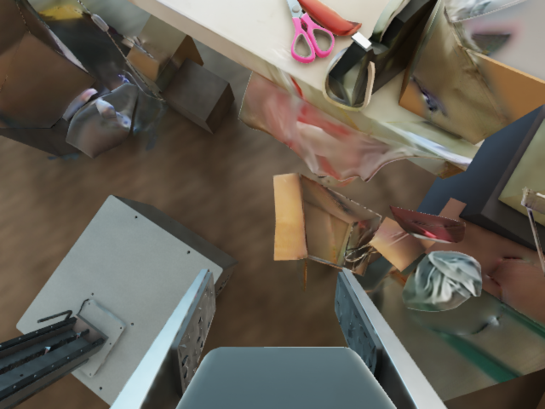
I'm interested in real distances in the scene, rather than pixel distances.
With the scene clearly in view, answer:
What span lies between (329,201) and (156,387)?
0.909 meters

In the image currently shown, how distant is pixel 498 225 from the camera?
2.250 ft

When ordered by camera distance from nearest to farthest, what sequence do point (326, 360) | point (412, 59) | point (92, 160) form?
point (326, 360) < point (412, 59) < point (92, 160)

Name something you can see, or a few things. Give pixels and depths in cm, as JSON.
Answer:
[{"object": "red handled utility knife", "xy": [316, 7], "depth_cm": 44.4}, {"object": "cardboard box", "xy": [450, 85], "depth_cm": 33.5}, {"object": "crumpled bag", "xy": [456, 277], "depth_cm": 60.8}, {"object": "pink handled scissors", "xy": [317, 29], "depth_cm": 43.7}]

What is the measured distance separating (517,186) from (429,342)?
55.2 cm

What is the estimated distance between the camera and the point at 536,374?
962 millimetres

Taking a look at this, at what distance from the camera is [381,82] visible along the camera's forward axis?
409 mm

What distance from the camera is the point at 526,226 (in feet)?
2.223

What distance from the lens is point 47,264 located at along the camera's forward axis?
1.161 m

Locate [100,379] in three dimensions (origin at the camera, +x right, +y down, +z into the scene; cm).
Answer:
(-58.6, 59.7, 74.5)

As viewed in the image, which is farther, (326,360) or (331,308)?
(331,308)

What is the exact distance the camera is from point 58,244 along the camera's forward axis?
3.857 ft

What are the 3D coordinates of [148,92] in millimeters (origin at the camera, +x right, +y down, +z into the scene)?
(-736, -666, 1298)

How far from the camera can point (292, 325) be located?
1.048m

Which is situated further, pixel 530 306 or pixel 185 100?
pixel 185 100

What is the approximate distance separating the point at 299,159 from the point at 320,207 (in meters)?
0.284

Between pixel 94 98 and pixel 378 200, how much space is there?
1.529 metres

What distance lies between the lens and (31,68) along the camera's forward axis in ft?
3.182
